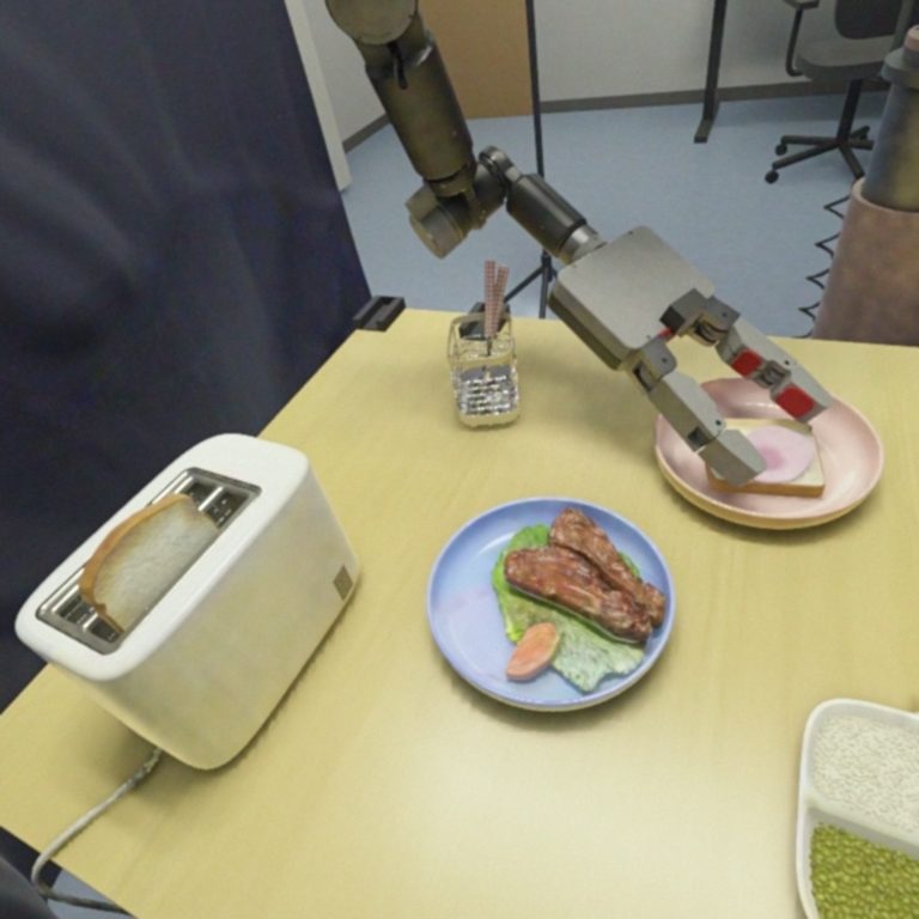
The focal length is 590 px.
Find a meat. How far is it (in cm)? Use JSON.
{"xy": [571, 588], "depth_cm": 50.0}
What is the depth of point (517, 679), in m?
0.481
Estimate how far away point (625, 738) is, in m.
0.444
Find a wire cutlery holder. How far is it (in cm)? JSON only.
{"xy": [493, 419], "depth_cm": 71.4}
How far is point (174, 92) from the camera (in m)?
1.425
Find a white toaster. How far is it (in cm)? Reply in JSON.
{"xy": [266, 574], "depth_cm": 45.2}
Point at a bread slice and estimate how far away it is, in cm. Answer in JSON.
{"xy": [114, 591], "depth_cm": 38.3}
